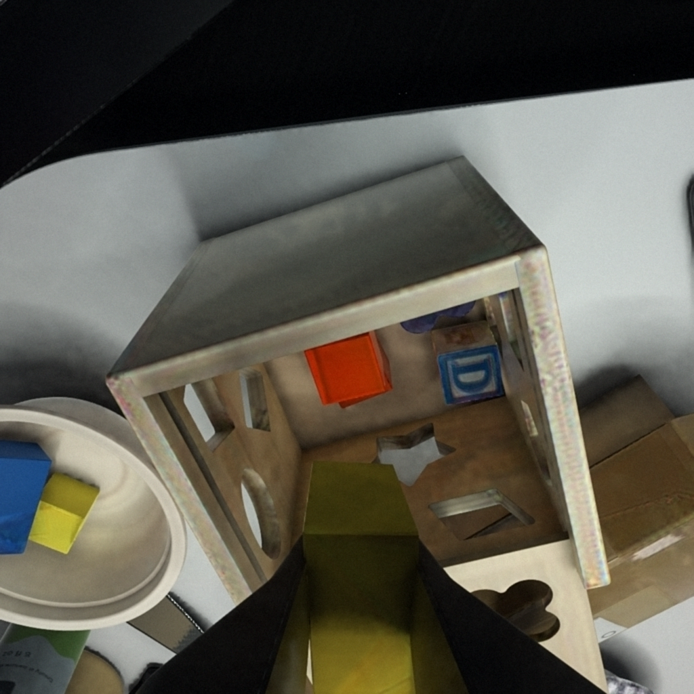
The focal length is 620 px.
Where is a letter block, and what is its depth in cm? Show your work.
Pixel: (459, 356)
Opposite edges: (461, 324), (475, 399)
Span in pixels = √((475 - 461)² + (399 - 324)²) = 76 px
Physical span ≈ 3.9 cm
Distance from the camera = focal length × physical span / span in pixels = 620 × 3.9 / 76 = 31.8 cm
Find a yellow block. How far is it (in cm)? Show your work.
Pixel: (53, 526)
Opposite edges: (38, 503), (84, 523)
Span in pixels = √((84 - 38)² + (523 - 503)²) = 50 px
Physical span ≈ 2.8 cm
Distance from the camera = focal length × physical span / span in pixels = 620 × 2.8 / 50 = 34.7 cm
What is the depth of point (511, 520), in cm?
31.5
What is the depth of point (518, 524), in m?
0.313
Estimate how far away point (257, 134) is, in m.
0.295
